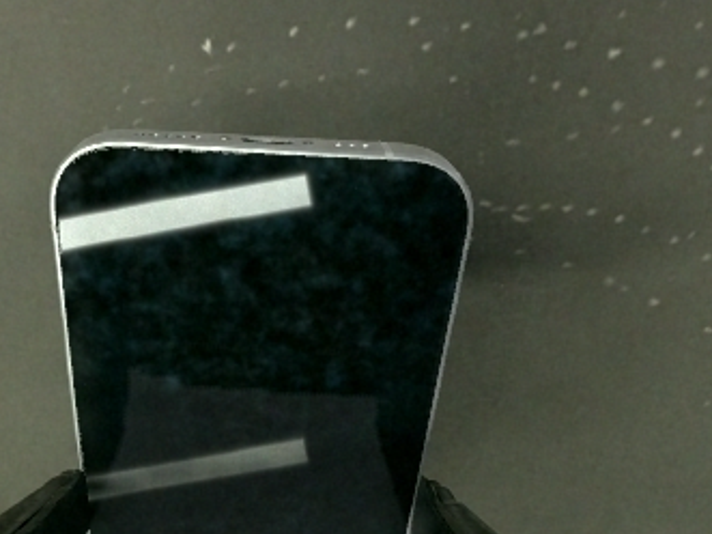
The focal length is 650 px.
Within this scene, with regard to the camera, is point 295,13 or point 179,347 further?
point 295,13

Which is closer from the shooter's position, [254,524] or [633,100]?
[254,524]

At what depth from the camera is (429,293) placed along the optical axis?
0.12 meters

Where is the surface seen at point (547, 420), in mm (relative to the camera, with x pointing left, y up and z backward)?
(-64, -52, -228)

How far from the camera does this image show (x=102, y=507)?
131 mm

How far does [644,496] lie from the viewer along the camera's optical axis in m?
0.25

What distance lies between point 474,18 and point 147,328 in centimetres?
11.1

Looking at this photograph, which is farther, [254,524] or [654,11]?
[654,11]

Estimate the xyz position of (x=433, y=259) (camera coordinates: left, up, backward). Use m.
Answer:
(-0.013, 0.001, -0.115)

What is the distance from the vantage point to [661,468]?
24.2cm

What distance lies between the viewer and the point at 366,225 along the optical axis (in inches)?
4.35

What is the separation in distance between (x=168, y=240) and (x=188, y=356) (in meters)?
0.02

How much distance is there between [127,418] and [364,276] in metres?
0.05

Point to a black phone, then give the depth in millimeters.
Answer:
(269, 261), 111 millimeters

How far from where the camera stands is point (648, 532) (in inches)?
10.15

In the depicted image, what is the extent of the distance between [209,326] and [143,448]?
0.03 meters

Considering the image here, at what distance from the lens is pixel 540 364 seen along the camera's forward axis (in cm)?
21.7

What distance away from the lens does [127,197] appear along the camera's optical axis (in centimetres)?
10.3
